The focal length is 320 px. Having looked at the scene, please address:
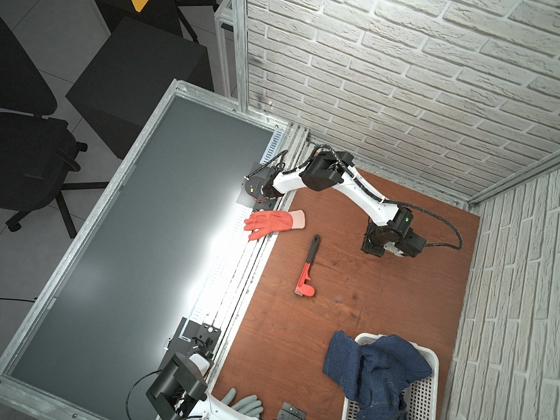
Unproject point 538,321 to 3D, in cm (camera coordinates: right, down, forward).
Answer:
(66.8, 28.9, 83.9)

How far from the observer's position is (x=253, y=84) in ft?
3.928

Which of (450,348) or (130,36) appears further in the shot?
(130,36)

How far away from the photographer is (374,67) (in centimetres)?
92.1

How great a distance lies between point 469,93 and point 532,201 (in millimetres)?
436

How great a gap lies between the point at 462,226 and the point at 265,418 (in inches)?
38.35

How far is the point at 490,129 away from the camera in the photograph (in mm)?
969

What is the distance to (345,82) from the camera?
1015mm

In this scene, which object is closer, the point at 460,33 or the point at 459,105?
the point at 460,33

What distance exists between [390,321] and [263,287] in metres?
0.450

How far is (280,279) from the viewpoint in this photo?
3.702 feet

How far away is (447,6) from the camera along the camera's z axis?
700 millimetres

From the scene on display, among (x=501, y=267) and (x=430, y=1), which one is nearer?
(x=430, y=1)

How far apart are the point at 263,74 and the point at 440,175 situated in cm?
77.8

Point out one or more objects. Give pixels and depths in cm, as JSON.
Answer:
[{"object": "white plastic basket", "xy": [425, 354], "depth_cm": 100.8}, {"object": "red glove", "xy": [292, 220], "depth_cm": 118.4}, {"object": "red pipe wrench", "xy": [309, 291], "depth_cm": 110.0}, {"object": "blue trousers", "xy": [364, 377], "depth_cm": 95.2}]

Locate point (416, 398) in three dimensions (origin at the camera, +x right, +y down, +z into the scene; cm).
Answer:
(42.4, 58.7, 100.9)

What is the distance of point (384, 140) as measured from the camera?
1.201 m

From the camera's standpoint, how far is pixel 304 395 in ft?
3.356
